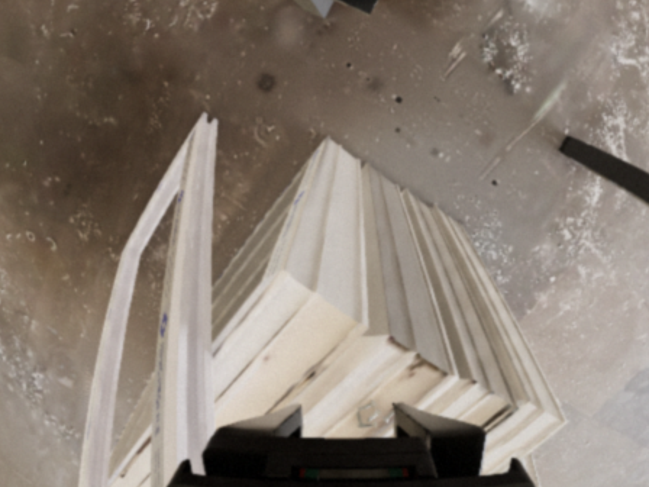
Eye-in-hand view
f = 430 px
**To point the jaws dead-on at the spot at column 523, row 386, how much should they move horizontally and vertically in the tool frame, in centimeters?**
Go 18.9 centimeters right and 9.4 centimeters down.

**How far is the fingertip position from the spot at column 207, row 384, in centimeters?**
The spot at column 207, row 384 is 19.4 centimeters away.

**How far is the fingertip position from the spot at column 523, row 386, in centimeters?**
The spot at column 523, row 386 is 29.8 centimeters away.

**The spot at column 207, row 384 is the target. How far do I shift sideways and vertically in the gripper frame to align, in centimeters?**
Go 11.9 centimeters left and 5.5 centimeters down.

